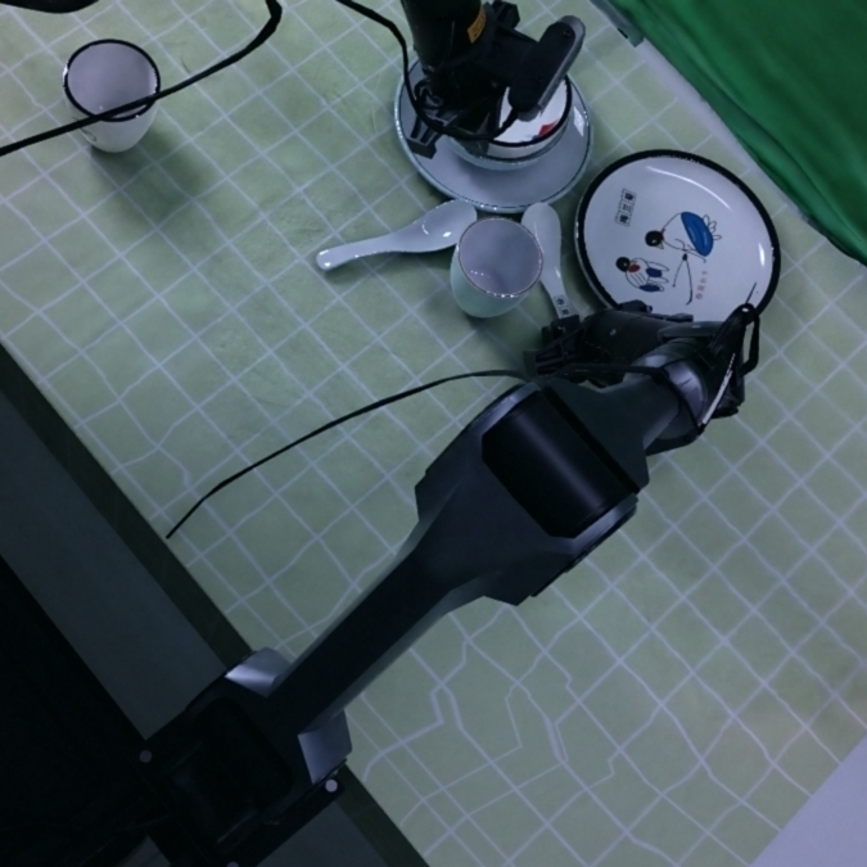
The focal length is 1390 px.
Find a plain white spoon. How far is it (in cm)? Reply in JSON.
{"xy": [443, 226], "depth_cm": 119.7}
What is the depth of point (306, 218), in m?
1.180
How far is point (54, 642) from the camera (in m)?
1.580
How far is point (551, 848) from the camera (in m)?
1.063
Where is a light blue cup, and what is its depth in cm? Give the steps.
Location: (501, 254)
Endpoints: (497, 215), (497, 315)
Size in the image = 315 - 215 = 100 px
Actual size ≈ 8.1 cm
Distance from the camera = focal length × actual size / size in the image = 1390 × 8.1 / 100 = 112.6 cm
